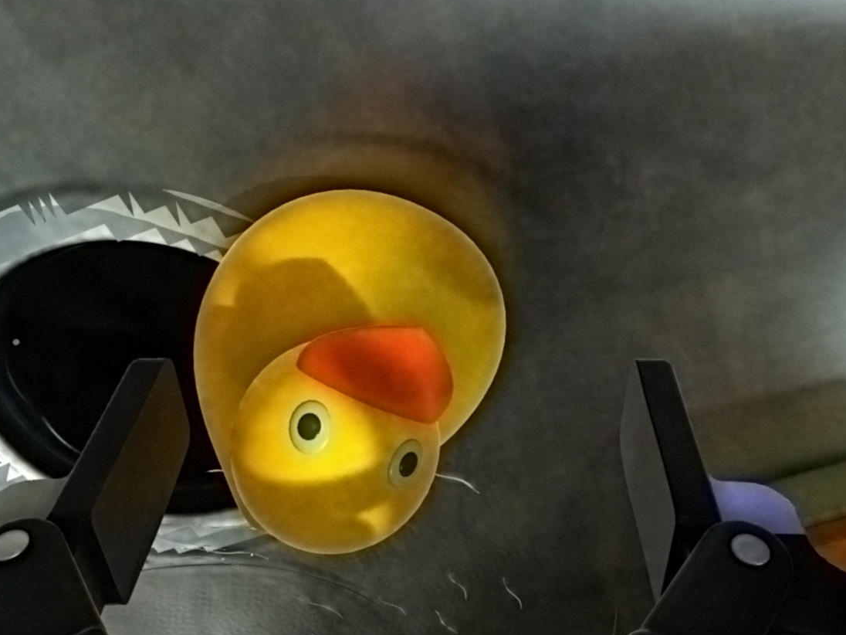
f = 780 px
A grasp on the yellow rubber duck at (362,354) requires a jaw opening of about 6 centimetres.
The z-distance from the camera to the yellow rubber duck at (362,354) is 12 centimetres.
